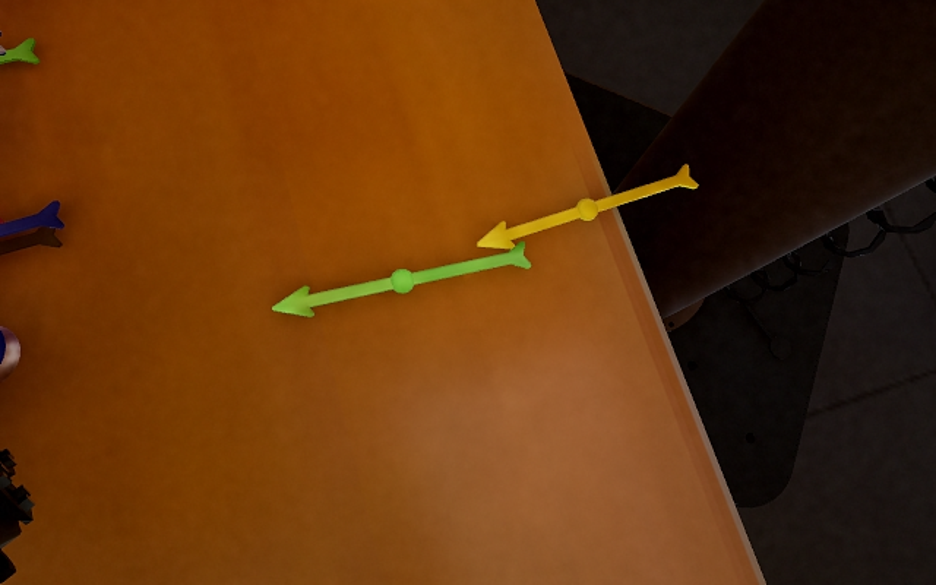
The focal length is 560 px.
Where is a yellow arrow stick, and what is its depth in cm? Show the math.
Pixel: (584, 211)
Edge pixels: (476, 244), (690, 177)
Apparent span = sqrt((690 - 476)^2 + (244 - 177)^2) = 224 px
Physical span ≈ 9.7 cm
Depth = focal length * physical span / apparent span = 560 * 9.7 / 224 = 24.2 cm
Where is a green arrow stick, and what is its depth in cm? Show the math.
Pixel: (402, 278)
Edge pixels: (272, 309), (523, 253)
Apparent span = sqrt((523 - 272)^2 + (309 - 253)^2) = 257 px
Physical span ≈ 9.7 cm
Depth = focal length * physical span / apparent span = 560 * 9.7 / 257 = 21.1 cm
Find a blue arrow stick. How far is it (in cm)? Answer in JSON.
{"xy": [9, 228], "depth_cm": 20.1}
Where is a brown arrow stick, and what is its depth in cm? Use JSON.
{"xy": [19, 243], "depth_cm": 20.3}
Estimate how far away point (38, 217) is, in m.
0.203
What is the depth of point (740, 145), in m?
0.372
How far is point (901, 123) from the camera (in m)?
0.289
